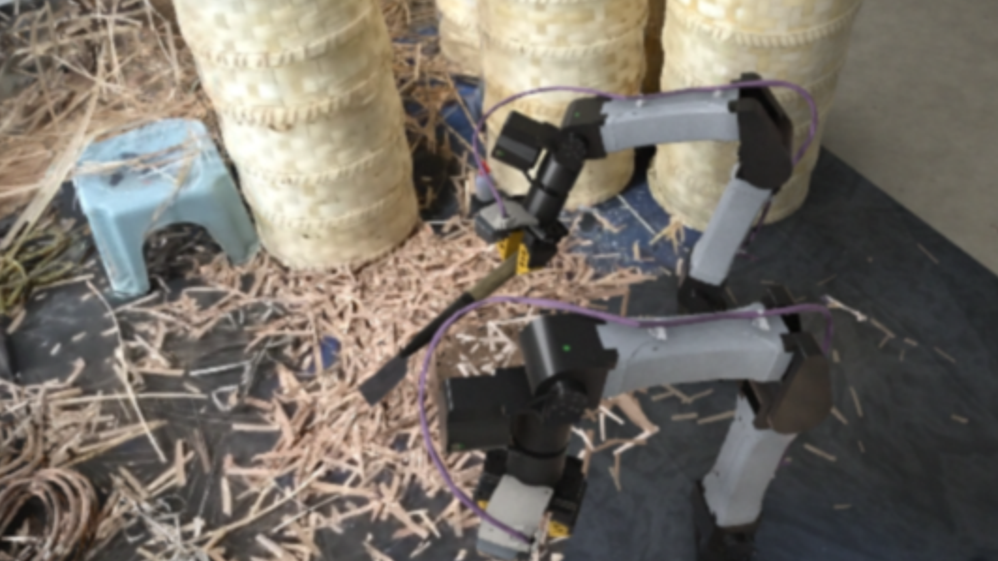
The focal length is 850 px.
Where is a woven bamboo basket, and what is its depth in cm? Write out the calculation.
Position in the image: (353, 171)
Opposite edges: (224, 142), (401, 99)
Span in pixels = sqrt((401 - 224)^2 + (142 - 99)^2) = 182 px
True span ≈ 28.8 cm
Depth = focal length * true span / span in pixels = 850 * 28.8 / 182 = 134.5 cm
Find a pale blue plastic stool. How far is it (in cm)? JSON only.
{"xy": [226, 211], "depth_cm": 141.7}
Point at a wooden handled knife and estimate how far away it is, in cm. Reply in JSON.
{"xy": [501, 274], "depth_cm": 128.6}
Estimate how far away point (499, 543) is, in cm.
80.3
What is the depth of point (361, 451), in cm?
125.1
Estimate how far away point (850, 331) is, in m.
1.434
